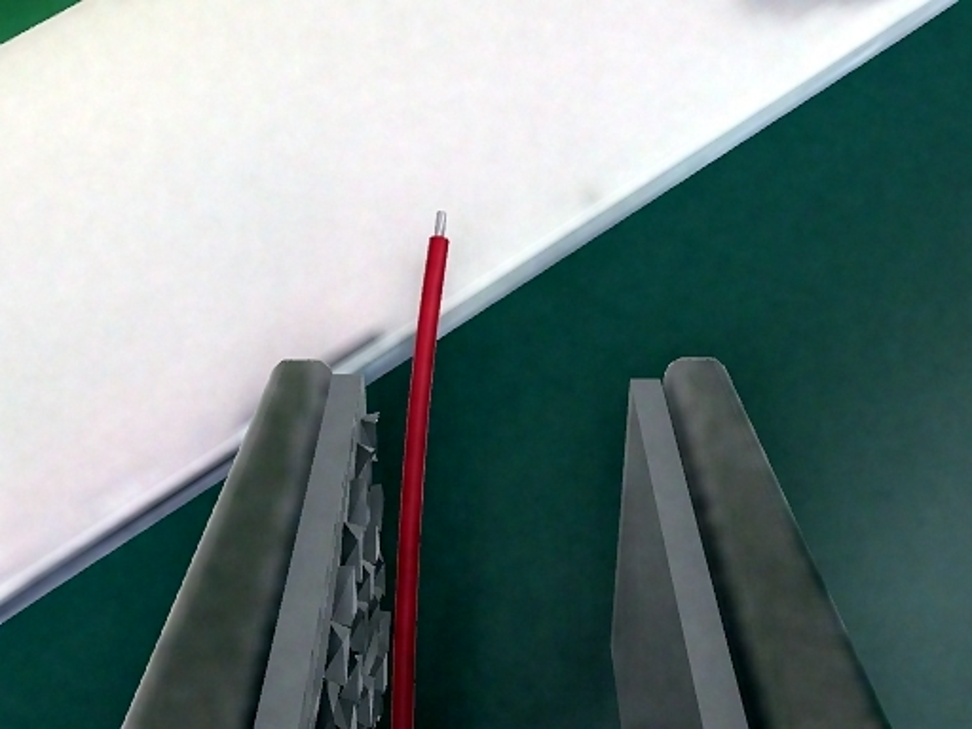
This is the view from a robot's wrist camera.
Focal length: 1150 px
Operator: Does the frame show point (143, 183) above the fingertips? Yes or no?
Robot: Yes.
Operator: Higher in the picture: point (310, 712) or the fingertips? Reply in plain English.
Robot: In the picture, the fingertips appear higher than point (310, 712).
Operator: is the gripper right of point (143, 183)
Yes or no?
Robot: yes
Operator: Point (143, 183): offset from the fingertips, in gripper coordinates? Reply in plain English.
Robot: The fingertips will meet point (143, 183) after a gripper-frame move of 3.3 centimeters left, 1.2 centimeters up and 3.6 centimeters forward.
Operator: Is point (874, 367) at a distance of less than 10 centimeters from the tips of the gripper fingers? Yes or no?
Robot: yes
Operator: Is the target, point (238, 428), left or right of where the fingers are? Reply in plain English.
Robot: To bring the tool in line with point (238, 428), nudge it left.
